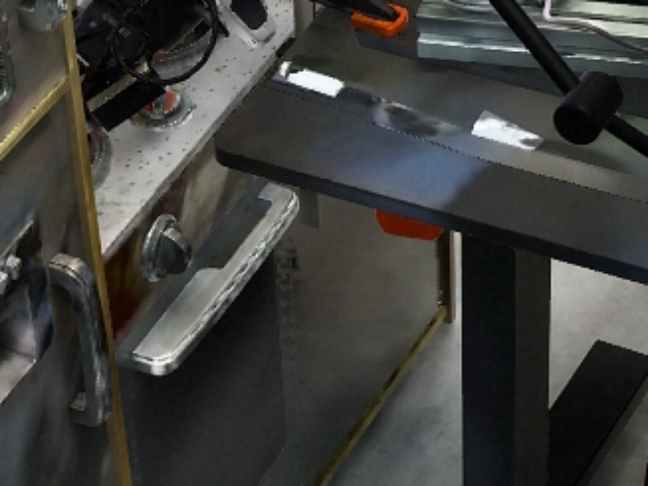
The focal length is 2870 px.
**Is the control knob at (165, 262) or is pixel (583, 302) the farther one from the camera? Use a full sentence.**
Of the control knob at (165, 262) and pixel (583, 302), the one with the larger depth is pixel (583, 302).

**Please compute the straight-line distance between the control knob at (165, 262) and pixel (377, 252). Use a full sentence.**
The straight-line distance between the control knob at (165, 262) and pixel (377, 252) is 0.49 m.

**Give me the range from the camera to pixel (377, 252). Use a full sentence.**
Along the camera's viewing axis, pixel (377, 252) is 2.75 m out.

